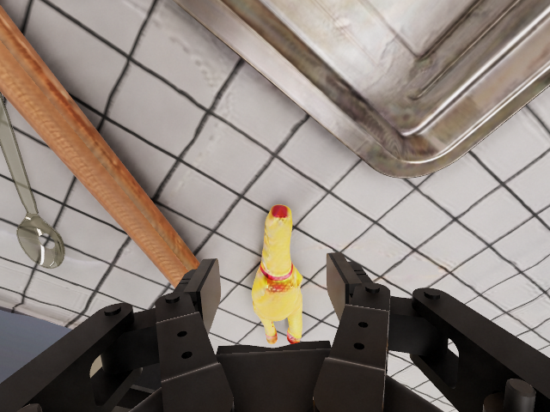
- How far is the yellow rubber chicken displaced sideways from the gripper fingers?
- 0.5 centimeters right.
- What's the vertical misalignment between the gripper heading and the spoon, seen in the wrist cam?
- 6.5 centimeters up.
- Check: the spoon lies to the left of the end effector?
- Yes.
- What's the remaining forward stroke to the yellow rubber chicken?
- 6.6 centimeters.
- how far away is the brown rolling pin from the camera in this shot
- 17.1 centimeters.
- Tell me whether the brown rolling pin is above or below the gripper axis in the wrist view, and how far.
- 5.1 centimeters up.
